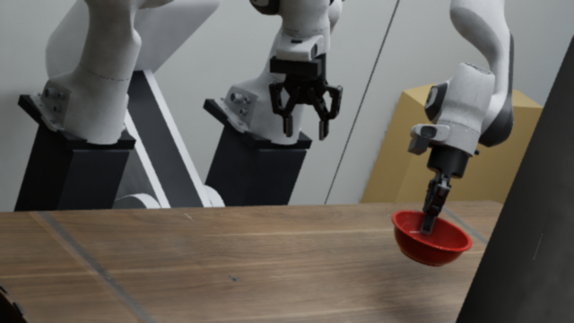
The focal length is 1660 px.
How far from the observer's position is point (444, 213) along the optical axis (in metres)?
3.714

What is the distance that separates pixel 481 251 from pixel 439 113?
411 millimetres

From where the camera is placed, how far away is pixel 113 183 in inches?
137.04

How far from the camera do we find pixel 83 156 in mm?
3394

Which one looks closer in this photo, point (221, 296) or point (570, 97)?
point (570, 97)

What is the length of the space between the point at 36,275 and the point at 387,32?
6.601 ft

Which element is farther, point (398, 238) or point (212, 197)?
point (212, 197)

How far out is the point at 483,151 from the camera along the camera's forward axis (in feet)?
16.229

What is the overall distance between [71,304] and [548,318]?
115.0 cm

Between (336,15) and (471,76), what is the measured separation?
1.397 ft

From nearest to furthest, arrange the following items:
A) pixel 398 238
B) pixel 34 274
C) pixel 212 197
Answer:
pixel 34 274 < pixel 398 238 < pixel 212 197

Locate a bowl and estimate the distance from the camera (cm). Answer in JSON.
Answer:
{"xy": [424, 248], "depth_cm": 313.1}

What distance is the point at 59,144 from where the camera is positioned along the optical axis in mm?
3383

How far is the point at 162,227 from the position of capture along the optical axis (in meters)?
3.181

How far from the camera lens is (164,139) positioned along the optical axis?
12.153 ft

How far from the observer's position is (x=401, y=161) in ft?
15.710

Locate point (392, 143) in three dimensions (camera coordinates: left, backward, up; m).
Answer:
(-0.306, -4.815, 0.053)

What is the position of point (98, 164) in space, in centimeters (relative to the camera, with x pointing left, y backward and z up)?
(39.0, -342.8, -0.6)
